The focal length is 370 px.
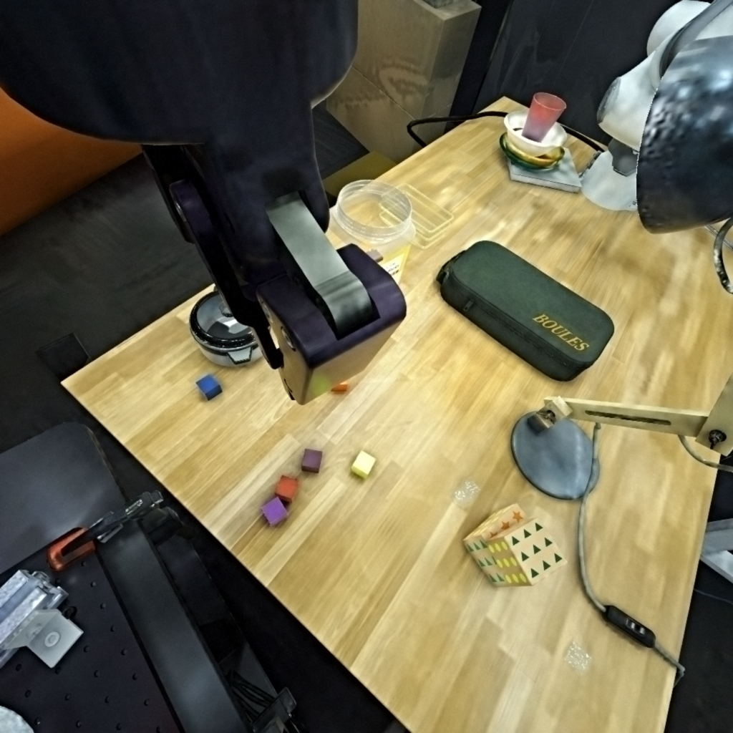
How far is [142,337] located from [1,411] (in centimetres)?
105.6

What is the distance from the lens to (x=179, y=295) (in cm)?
157.9

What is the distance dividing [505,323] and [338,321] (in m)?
0.67

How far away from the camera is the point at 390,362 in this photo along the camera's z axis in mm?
668

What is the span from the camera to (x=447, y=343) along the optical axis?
70.8 cm

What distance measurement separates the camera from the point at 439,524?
536 mm

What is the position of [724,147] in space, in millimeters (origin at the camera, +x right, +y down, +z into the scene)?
(272, -167, 285)

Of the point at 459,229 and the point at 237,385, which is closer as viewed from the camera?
the point at 237,385

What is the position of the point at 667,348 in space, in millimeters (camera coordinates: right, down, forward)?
(630, -37, 785)

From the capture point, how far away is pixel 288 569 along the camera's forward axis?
1.578 ft

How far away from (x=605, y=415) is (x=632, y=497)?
0.601 feet

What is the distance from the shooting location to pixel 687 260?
96.0cm

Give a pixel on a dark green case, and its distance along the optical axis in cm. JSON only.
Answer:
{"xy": [572, 323], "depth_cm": 68.2}

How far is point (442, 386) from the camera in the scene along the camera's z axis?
65.8 cm

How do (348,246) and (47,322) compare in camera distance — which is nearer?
(348,246)

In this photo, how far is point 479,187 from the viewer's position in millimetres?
995

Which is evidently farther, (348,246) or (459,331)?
(459,331)

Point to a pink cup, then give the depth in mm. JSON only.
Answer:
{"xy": [549, 106], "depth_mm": 1007}

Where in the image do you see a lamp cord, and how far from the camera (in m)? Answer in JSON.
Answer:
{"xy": [590, 596], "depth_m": 0.507}

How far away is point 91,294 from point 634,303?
72.93 inches
